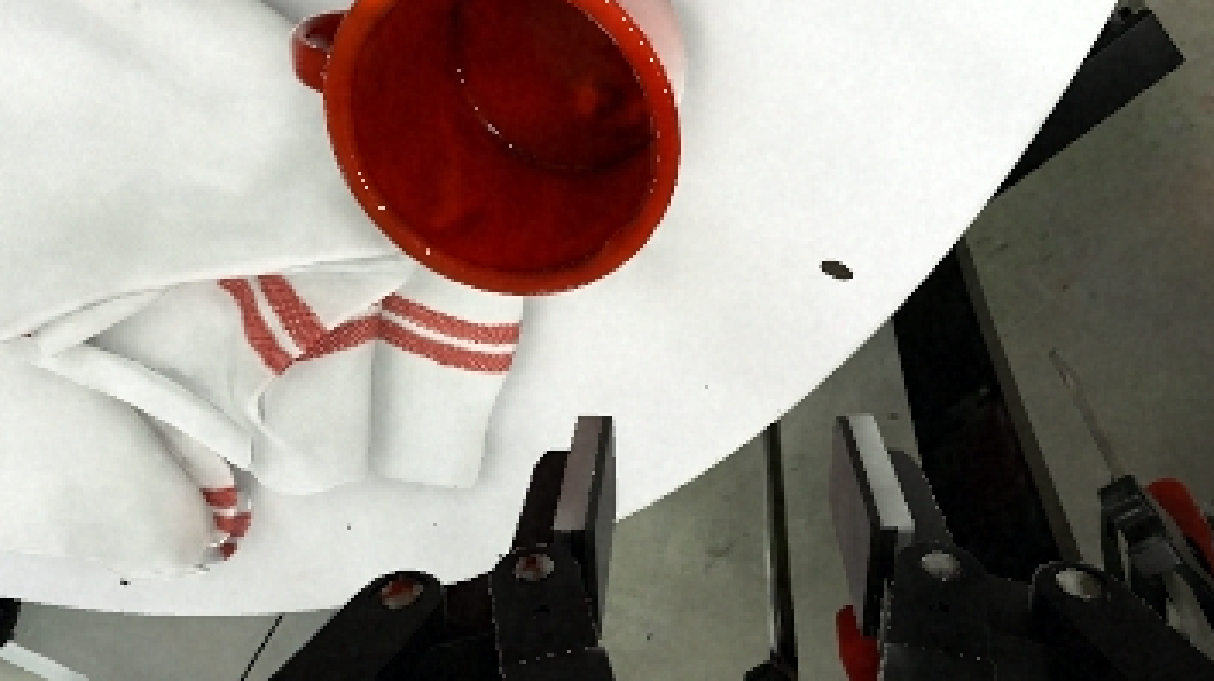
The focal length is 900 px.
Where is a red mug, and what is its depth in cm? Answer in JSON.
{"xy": [479, 135], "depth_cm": 30.4}
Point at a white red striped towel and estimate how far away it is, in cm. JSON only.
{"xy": [60, 115], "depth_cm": 31.1}
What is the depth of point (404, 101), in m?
0.263
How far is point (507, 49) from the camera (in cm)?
29.3
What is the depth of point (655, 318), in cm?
34.7
